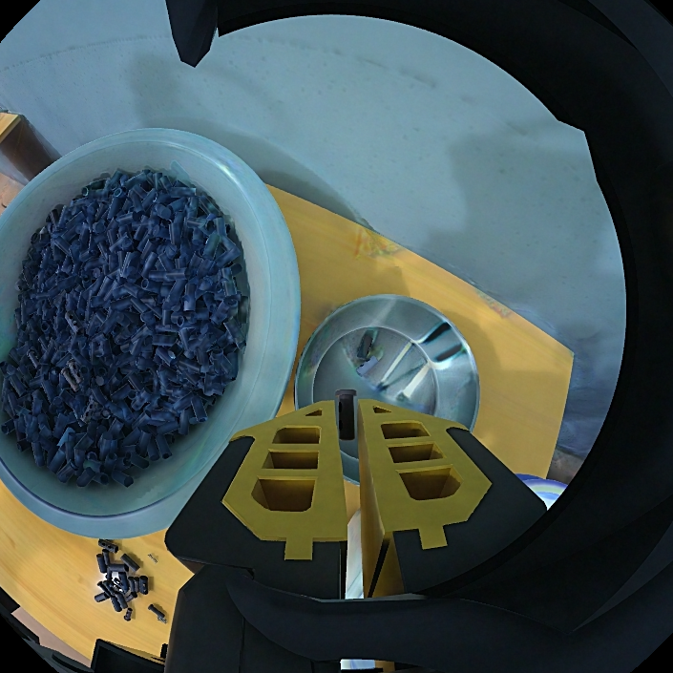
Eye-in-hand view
Of the surface at (600, 394) and the surface at (318, 334), the lower depth value goes to the surface at (318, 334).
Seen from the camera, the surface at (99, 305) lies at a depth of 189 millimetres.
The direct distance between the surface at (445, 95) and the surface at (93, 343) works out to 286 millimetres.
As for the surface at (399, 109) and the surface at (93, 343), the farther away is the surface at (93, 343).
The depth gap between the surface at (445, 95) and the farther surface at (149, 130) is 38 millimetres.
